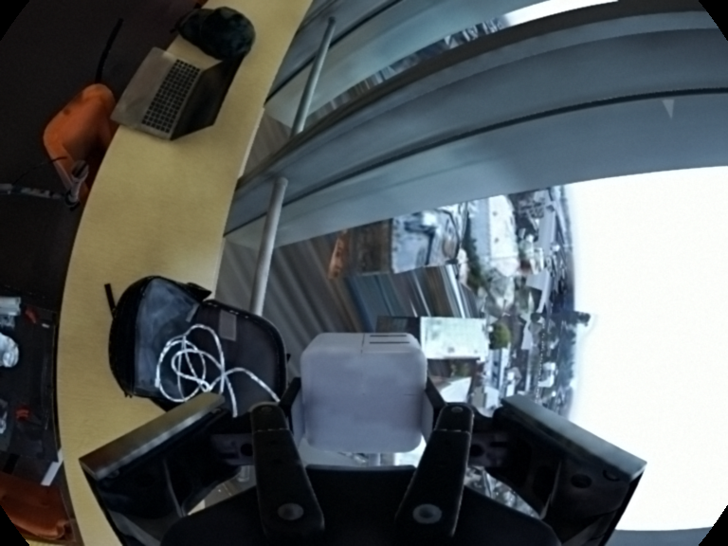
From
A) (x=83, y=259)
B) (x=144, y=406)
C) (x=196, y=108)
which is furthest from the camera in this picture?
(x=196, y=108)

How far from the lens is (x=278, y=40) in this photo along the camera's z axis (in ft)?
3.407

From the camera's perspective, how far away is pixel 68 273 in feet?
1.685

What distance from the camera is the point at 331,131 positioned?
613 millimetres

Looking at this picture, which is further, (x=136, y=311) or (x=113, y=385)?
(x=113, y=385)

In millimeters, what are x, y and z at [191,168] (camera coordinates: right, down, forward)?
(-552, -335, 799)

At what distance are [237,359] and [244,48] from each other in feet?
3.468

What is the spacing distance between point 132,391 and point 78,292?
38.7 cm

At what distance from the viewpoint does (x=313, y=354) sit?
0.122 meters

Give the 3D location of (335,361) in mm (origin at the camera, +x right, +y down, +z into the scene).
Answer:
(-12, 37, 122)

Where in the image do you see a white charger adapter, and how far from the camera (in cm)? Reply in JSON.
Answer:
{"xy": [385, 392], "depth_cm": 12.1}

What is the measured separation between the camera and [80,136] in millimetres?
565

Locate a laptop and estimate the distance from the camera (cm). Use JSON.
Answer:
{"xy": [161, 96], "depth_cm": 68.8}

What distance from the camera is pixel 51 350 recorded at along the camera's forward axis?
1.471ft

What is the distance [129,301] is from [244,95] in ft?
2.918

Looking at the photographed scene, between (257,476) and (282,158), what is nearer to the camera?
(257,476)

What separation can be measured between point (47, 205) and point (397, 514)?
177.8 cm

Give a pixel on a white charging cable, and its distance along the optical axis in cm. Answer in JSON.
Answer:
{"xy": [219, 346], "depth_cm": 34.6}

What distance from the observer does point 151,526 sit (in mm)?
37

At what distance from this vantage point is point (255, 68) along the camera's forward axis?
0.963 meters
